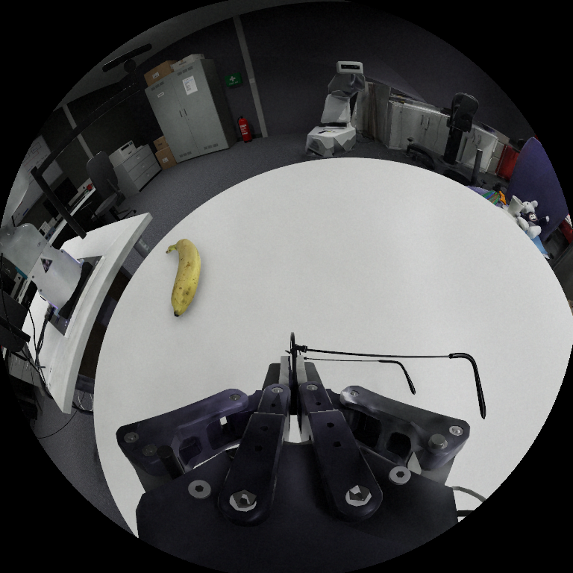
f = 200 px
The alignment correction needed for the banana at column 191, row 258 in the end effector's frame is 17.0 centimetres to the left and 8.7 centimetres up.
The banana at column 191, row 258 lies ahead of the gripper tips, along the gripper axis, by 20.3 centimetres.
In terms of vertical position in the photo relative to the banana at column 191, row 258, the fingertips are further down.
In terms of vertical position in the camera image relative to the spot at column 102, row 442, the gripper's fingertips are further up.
